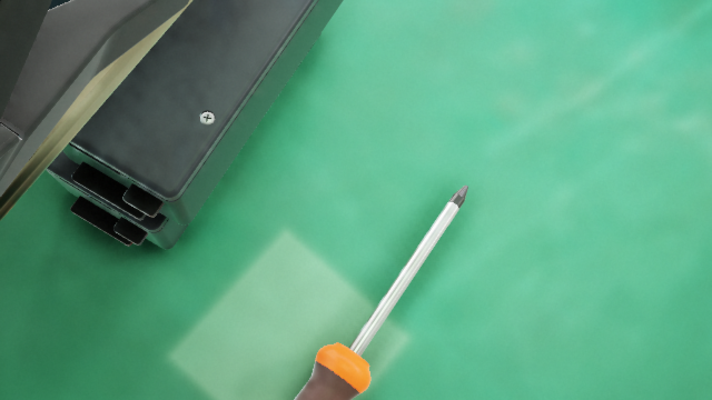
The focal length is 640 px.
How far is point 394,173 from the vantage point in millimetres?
240

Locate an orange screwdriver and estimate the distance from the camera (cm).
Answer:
(343,377), 19.9 cm

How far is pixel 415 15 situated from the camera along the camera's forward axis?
0.850 feet

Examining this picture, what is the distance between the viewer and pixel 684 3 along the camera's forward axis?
279mm

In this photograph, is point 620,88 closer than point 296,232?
No

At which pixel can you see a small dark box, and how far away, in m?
(148, 200), 0.166 m

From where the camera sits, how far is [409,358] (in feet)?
0.73

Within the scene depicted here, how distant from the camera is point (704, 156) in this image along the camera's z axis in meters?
0.26

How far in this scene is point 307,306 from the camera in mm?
222

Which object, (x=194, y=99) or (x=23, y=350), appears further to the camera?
(x=23, y=350)

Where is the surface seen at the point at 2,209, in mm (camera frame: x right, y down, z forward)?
(-63, 2, 113)

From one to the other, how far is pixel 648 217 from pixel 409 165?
0.10 m

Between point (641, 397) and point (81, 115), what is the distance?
0.21 metres

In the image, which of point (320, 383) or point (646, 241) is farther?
point (646, 241)

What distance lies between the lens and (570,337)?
232mm

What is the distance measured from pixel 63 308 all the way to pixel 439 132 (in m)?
0.15

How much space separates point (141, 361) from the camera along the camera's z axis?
211 mm

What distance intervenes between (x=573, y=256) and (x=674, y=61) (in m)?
0.10

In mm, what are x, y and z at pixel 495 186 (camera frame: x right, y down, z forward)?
(53, -5, 244)
